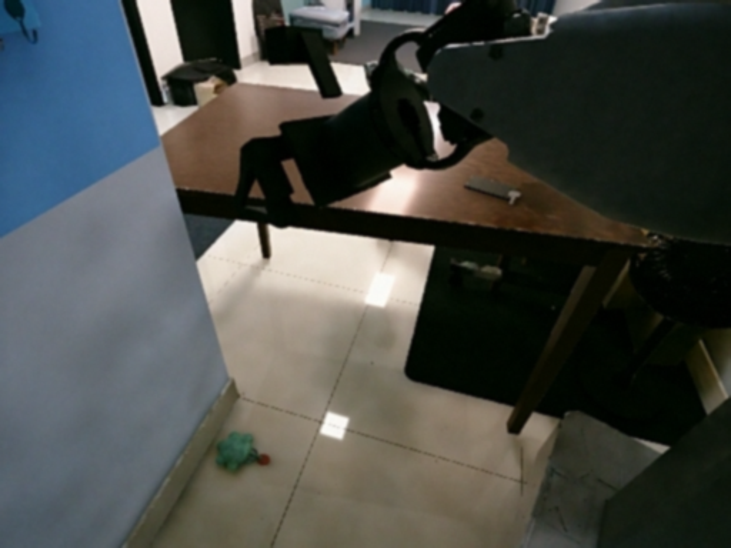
Prompt: Give me the depth of the green plush toy seen at (230, 447). Answer in m. No need to be exact.
Response: 1.12

Prompt: Tell me the distance from the viewpoint to the dark card holder seen at (473, 183). Answer in m. No need to be exact.
Response: 0.88

Prompt: the depth at the surface at (321, 431) (m)? No need to be exact.
Response: 1.21

